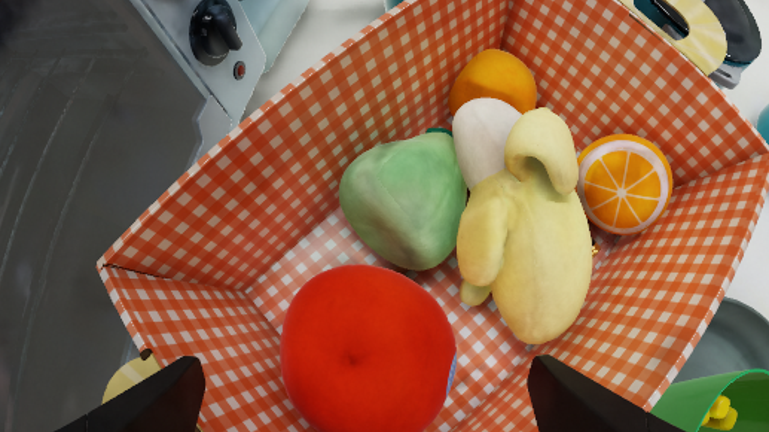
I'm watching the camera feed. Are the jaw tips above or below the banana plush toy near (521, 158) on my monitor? below
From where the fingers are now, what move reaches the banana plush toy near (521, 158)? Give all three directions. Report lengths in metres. right: 0.064 m, up: 0.045 m, forward: 0.074 m
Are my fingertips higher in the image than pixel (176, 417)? yes
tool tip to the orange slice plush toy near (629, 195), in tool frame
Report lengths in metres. right: 0.135 m, up: 0.027 m, forward: 0.088 m
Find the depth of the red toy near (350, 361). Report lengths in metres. about 0.126 m
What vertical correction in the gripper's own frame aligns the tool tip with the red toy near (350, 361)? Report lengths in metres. down: 0.017 m
